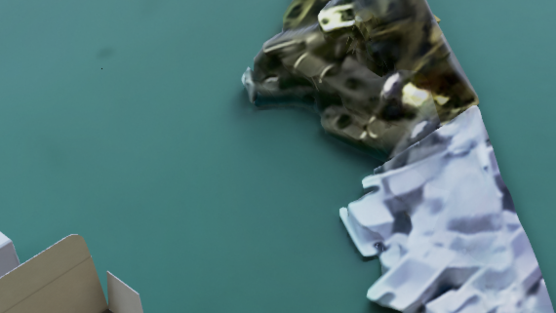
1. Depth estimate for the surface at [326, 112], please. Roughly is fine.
68 cm
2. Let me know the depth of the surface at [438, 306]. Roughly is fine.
51 cm
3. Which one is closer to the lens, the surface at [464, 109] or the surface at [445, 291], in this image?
The surface at [445, 291]
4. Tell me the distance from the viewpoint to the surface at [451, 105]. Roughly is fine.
67 cm
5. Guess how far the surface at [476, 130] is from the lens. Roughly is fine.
64 cm
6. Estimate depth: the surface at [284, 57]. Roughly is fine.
71 cm
